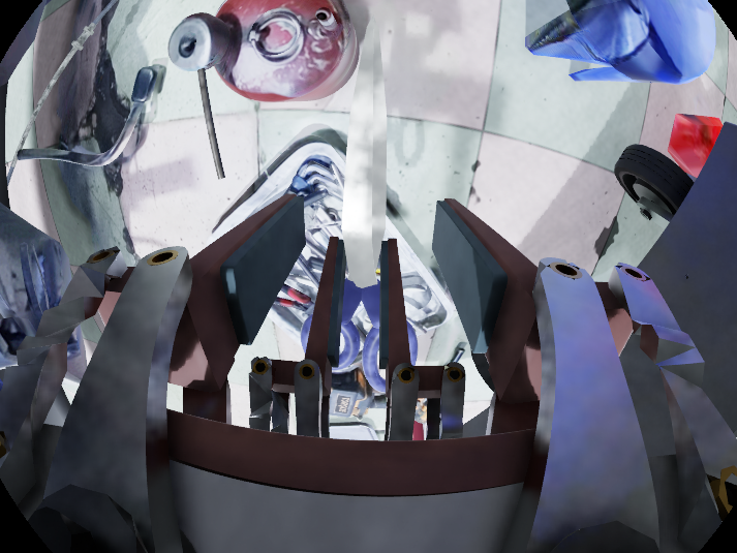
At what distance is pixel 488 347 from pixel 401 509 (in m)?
0.05

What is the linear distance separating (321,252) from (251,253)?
35.9 cm

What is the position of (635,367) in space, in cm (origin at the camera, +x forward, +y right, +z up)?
(18.1, 24.0, -8.4)

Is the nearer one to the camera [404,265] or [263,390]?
[263,390]

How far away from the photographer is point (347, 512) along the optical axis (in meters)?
0.02

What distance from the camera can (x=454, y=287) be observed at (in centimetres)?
7.8

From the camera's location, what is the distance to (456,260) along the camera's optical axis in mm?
77

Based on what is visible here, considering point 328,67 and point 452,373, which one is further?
point 328,67

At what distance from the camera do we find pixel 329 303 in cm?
12.5

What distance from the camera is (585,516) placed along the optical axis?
1.0 cm

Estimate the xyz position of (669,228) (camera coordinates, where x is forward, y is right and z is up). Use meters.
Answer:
(0.182, 0.301, 0.046)

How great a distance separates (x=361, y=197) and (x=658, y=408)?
11.15 inches

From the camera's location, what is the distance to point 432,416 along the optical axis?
0.397 ft

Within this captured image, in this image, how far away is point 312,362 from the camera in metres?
0.11

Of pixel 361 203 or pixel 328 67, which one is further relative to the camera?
pixel 328 67

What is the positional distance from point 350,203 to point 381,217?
0.055ft

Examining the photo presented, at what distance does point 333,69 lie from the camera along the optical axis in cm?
19.5
